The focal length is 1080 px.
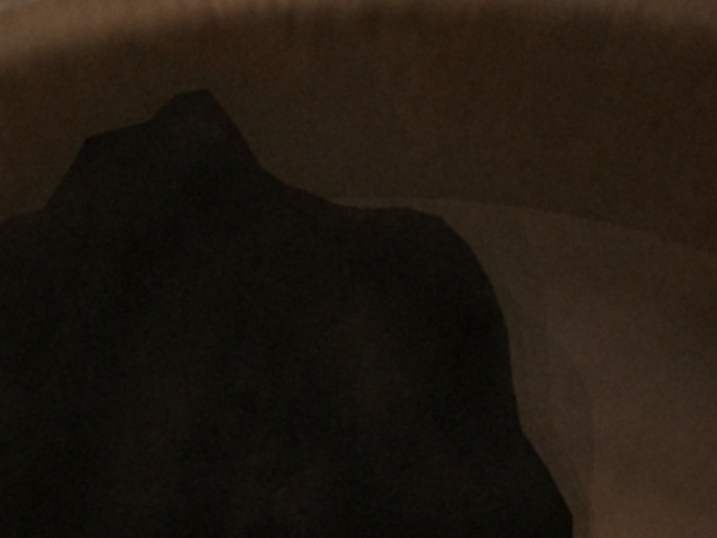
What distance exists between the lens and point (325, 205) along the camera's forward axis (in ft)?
0.441

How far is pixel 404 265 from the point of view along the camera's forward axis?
129 mm

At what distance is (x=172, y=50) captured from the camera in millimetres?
143

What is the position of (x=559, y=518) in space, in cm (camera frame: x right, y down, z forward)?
(2.3, 2.8, 12.6)

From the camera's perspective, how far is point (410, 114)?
16.3 centimetres

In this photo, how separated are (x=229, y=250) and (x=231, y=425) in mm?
22

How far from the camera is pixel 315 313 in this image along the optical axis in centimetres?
12.4

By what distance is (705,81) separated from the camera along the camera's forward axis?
15.2 cm

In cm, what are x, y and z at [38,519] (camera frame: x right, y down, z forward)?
(-3.3, 2.6, 11.1)

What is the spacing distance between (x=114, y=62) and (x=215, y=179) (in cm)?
2.5

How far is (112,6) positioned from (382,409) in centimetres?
6.1

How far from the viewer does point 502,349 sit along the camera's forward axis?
5.12 inches

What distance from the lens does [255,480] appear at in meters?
0.108

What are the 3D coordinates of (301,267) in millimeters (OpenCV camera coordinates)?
(-7, 0, 128)

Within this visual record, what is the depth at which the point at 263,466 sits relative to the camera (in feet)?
0.354
